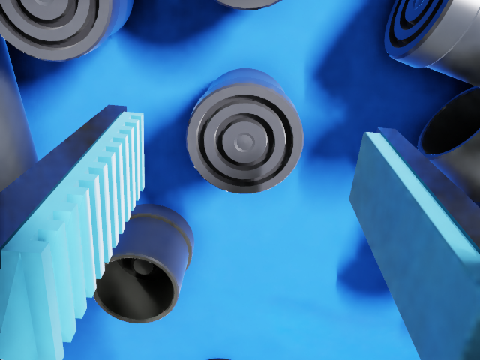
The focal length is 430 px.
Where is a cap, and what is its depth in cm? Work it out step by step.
Pixel: (232, 116)
Edge pixels: (207, 182), (283, 89)
Size in pixels = sqrt((283 - 207)^2 + (182 - 89)^2) = 120 px
True size: about 3.4 cm
Distance = focal length * true size / size in pixels = 430 * 3.4 / 120 = 12.2 cm
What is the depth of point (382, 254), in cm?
7.0
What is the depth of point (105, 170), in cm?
6.1
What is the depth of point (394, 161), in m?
0.072
